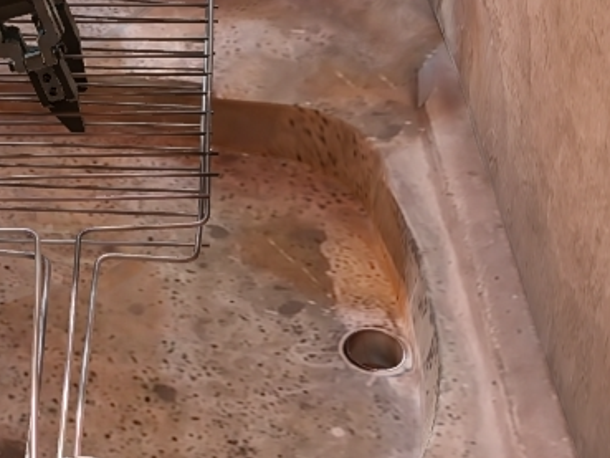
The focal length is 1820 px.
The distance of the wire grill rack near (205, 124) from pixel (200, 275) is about 0.19 m.
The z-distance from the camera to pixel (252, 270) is 1.23 m.
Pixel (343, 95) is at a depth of 1.32 m.
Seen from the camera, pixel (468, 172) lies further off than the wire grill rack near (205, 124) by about 0.20 m.
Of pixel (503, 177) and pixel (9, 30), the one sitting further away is pixel (503, 177).
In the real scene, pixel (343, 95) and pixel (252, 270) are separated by 0.17 m, point to point.
